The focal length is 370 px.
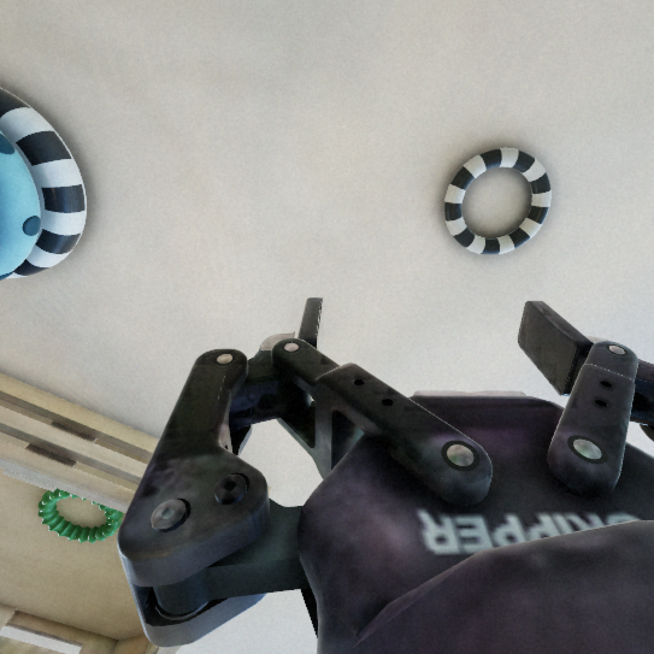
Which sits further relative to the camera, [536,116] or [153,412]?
[153,412]

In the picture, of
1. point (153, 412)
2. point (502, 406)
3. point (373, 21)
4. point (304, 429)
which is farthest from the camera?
point (153, 412)

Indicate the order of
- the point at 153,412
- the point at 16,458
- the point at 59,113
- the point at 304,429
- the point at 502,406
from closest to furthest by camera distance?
the point at 502,406 < the point at 304,429 < the point at 59,113 < the point at 16,458 < the point at 153,412

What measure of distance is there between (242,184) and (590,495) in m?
0.206

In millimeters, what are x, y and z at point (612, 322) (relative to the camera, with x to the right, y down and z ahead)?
(196, -5, 239)

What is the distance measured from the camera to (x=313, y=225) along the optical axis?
219mm

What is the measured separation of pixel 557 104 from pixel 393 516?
220 mm

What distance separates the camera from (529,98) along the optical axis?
7.00 inches

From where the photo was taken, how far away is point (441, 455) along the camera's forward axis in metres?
0.071

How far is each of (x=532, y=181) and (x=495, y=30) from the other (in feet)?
0.259

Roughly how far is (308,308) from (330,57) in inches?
5.37

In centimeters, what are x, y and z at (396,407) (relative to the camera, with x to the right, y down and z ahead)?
(1.6, 1.7, 8.3)

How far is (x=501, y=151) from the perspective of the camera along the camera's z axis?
0.603 feet

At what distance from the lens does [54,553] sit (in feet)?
1.225

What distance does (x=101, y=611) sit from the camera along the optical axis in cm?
41.5

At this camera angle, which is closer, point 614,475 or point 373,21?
point 614,475

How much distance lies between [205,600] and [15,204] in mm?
193

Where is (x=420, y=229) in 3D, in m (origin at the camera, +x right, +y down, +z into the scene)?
(0.059, -0.061, 0.216)

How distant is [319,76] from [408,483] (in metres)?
0.194

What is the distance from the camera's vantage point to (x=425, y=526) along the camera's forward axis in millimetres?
67

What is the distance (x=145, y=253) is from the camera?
234mm

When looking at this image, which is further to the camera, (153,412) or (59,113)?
(153,412)

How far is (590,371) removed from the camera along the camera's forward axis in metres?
0.092
